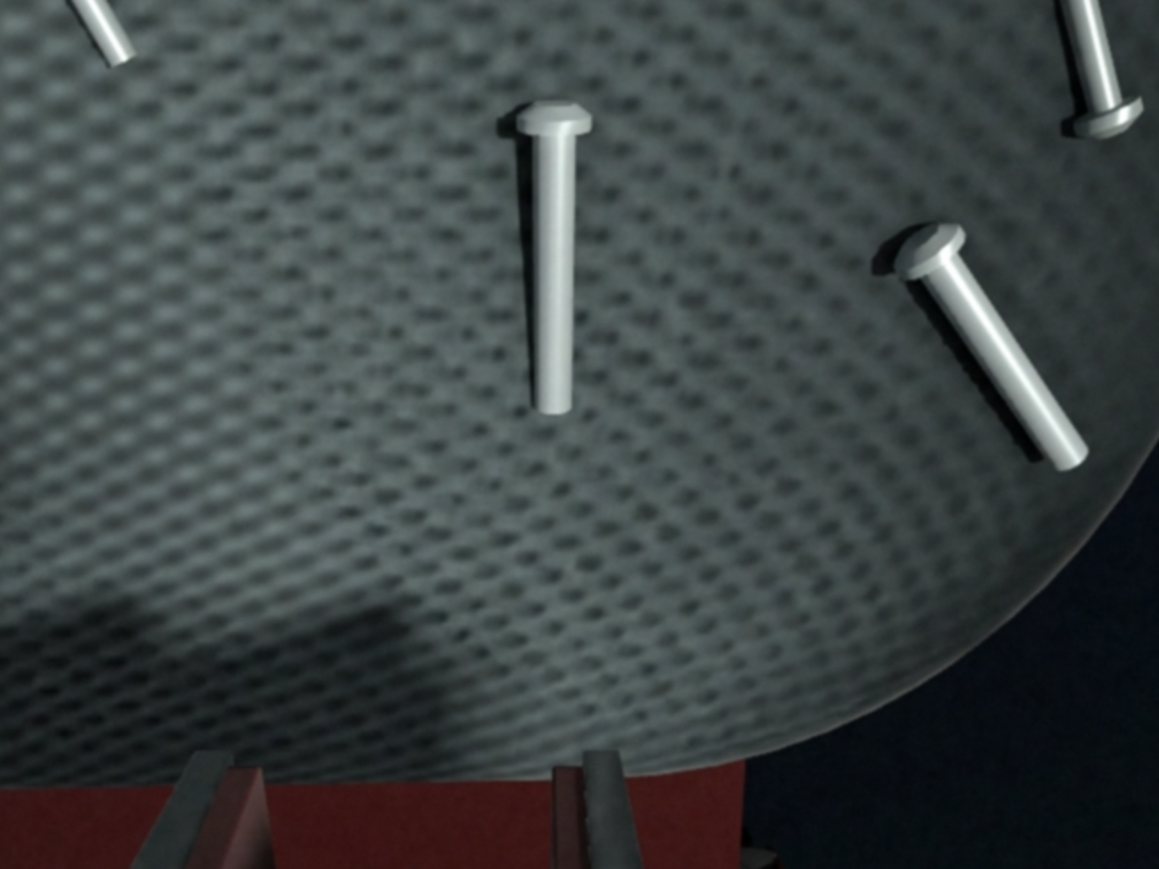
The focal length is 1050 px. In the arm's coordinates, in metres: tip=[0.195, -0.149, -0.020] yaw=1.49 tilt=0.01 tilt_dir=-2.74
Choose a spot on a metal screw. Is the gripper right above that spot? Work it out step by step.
Metal screw: pixel (556, 158)
Spot straight below the gripper: (448, 628)
Error right in the picture ~ 0.015 m
Error up in the picture ~ 0.061 m
Picture right, in the arm's axes = (cos(yaw), sin(yaw)) = (cos(1.49), sin(1.49)) = (0.081, 0.997)
Picture up, in the arm's axes = (-sin(yaw), cos(yaw)) = (-0.997, 0.081)
Move = error right * picture right + error up * picture up = 0.015 * (0.081, 0.997) + 0.061 * (-0.997, 0.081) = (-0.060, 0.020) m
Target = tip + move = (0.195, -0.149) + (-0.060, 0.020) = (0.135, -0.129) m
Length of the move = sqrt((-0.060)**2 + 0.020**2) = 0.063 m
Lined up (within 0.02 m)? 0.063 >= 0.02, so no
